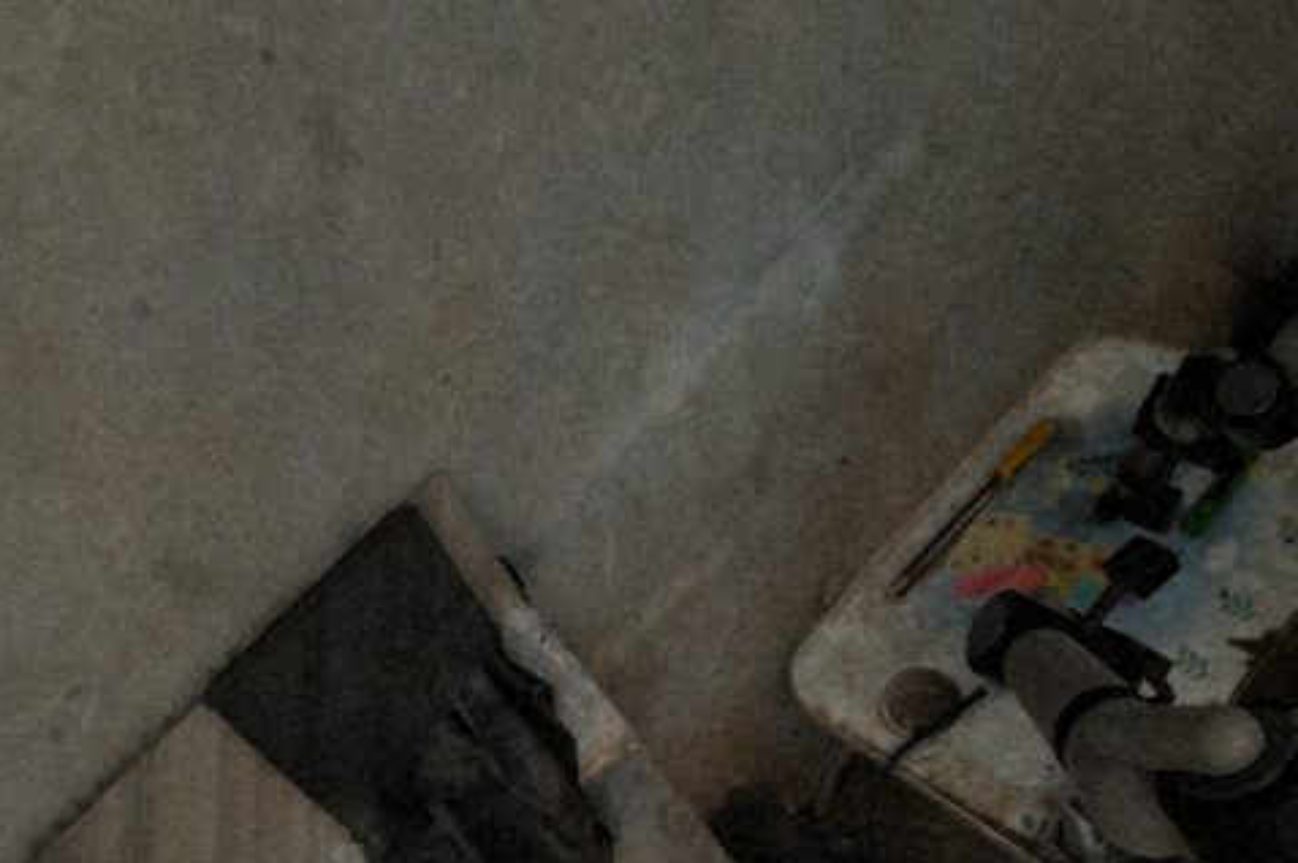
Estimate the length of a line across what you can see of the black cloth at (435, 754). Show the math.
Real size ≈ 16.8 cm
Edge pixels: (350, 835), (526, 669)
Apparent size = √((526 − 350)² + (835 − 669)²) = 242 px
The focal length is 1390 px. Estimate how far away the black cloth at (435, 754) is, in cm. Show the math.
Distance = focal length × real size ÷ apparent size = 1390 × 16.8 ÷ 242 = 96.5 cm
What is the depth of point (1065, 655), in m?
0.871
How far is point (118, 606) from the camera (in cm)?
83.3
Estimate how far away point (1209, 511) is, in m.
1.379
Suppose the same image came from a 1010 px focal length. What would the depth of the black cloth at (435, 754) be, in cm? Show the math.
Distance = focal length × real size ÷ apparent size = 1010 × 16.8 ÷ 242 = 70.1 cm
